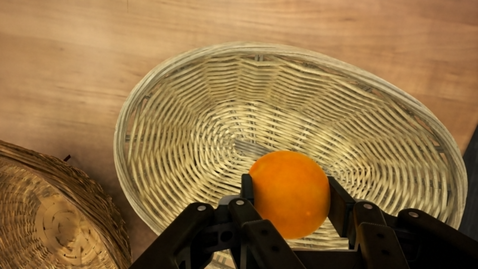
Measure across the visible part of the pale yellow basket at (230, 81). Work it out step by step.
Actual size ~ 20.5 cm
Edge pixels: (113, 140), (450, 133)
Size in pixels = sqrt((450 - 113)**2 + (140 - 133)**2) = 337 px
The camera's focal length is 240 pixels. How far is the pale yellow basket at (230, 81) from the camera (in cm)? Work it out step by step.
Distance = focal length * actual size / size in pixels = 240 * 20.5 / 337 = 14.6 cm
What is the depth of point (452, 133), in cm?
19.6
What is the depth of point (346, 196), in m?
0.131
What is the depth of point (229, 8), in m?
0.174
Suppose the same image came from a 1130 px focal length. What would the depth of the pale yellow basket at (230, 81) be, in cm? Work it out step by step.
Distance = focal length * actual size / size in pixels = 1130 * 20.5 / 337 = 68.7 cm
